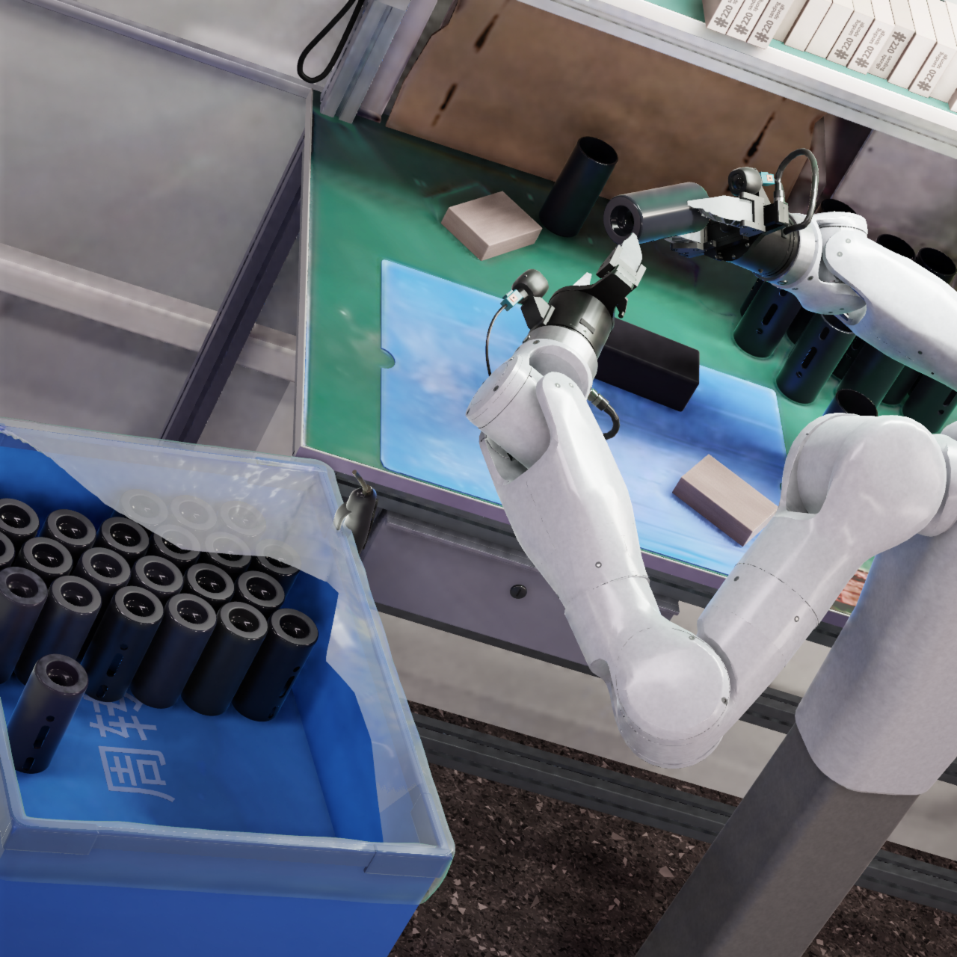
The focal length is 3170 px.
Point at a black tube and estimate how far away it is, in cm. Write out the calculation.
Location: (571, 189)
Opposite edges: (553, 233), (603, 140)
Size in the image = √((603 − 553)² + (233 − 140)²) = 106 px
Real size ≈ 12.2 cm
Distance from the camera = focal length × real size / size in the image = 3170 × 12.2 / 106 = 364.8 cm
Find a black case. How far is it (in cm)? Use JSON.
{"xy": [635, 357], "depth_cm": 348.3}
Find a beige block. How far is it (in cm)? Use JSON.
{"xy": [493, 215], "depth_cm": 362.3}
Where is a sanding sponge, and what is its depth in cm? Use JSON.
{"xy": [947, 39], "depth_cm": 343.1}
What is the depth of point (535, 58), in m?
3.675
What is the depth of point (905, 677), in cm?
308.1
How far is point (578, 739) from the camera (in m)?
4.446
